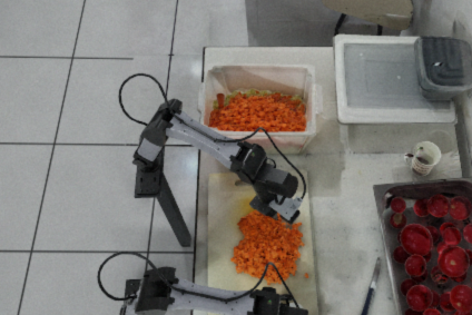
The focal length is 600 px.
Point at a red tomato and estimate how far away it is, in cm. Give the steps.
Location: (453, 265)
Edges: (437, 261), (469, 261)
Size in pixels = 469 - 437 = 32 px
True size ≈ 8.5 cm
Distance = focal length * true size / size in pixels = 600 * 8.5 / 32 = 159.4 cm
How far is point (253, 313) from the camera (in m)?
1.280
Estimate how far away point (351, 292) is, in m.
1.707
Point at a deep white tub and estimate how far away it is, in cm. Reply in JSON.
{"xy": [216, 82], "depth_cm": 190.5}
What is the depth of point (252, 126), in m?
1.805
